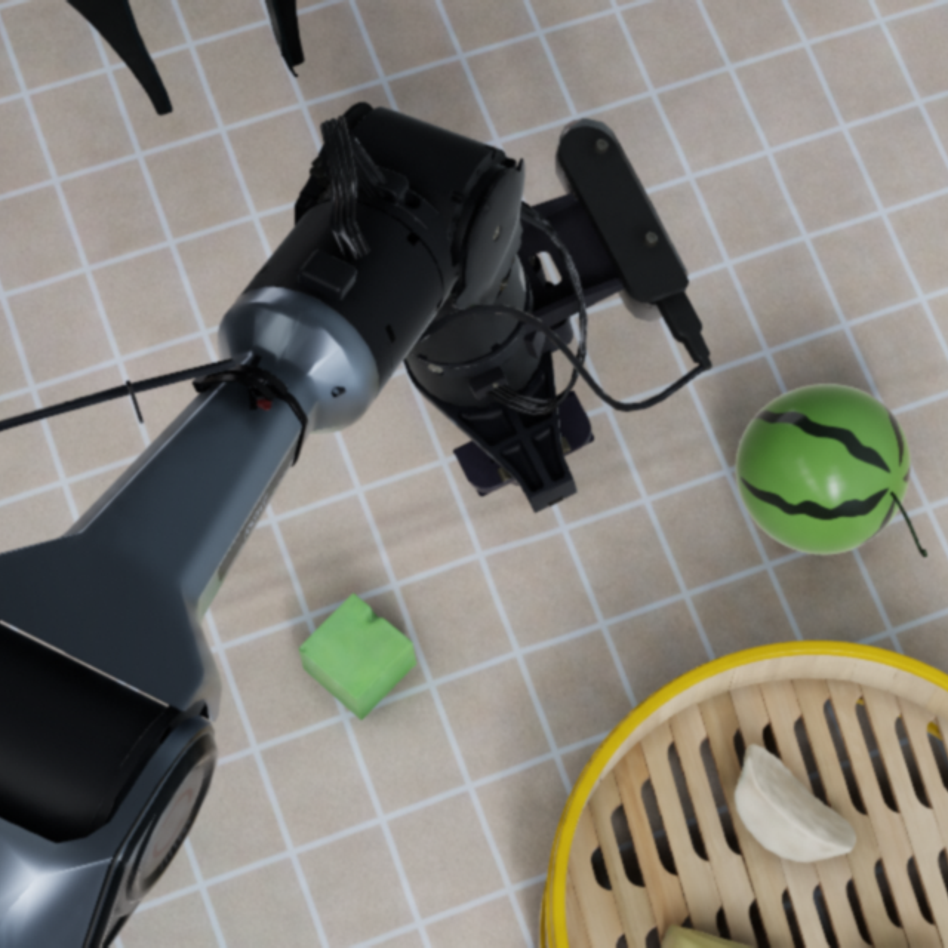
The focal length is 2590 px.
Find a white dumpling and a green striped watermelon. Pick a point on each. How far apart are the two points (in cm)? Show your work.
White dumpling: at (799, 824), depth ≈ 104.7 cm
Green striped watermelon: at (845, 446), depth ≈ 108.0 cm
Offset across the image ≈ 15.5 cm
Depth offset = 108.0 − 104.7 = 3.3 cm
Distance = √(offset across the image² + depth offset²) = √(15.5² + 3.3²) = 15.8 cm
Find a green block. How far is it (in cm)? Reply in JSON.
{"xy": [335, 656], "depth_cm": 107.6}
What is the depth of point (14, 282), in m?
1.158
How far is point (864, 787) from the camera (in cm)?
107.8
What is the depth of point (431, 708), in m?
1.104
